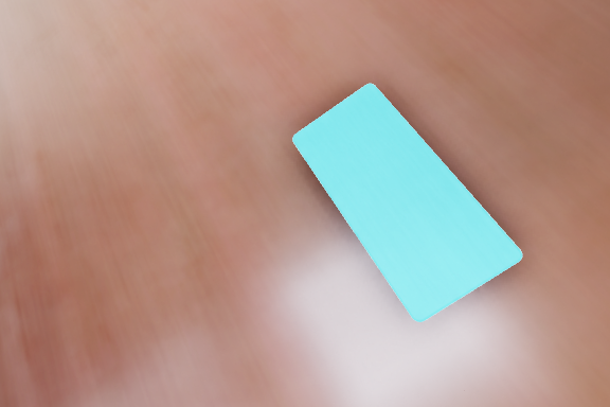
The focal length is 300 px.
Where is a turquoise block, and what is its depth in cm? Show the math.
Pixel: (348, 146)
Edges: (341, 101), (471, 291)
Size in the image = sqrt((471 - 341)**2 + (291 - 101)**2) = 230 px
True size ~ 5.8 cm
Distance = focal length * true size / size in the image = 300 * 5.8 / 230 = 7.6 cm
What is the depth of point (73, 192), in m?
0.123
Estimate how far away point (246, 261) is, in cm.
9.7
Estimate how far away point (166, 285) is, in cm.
10.2
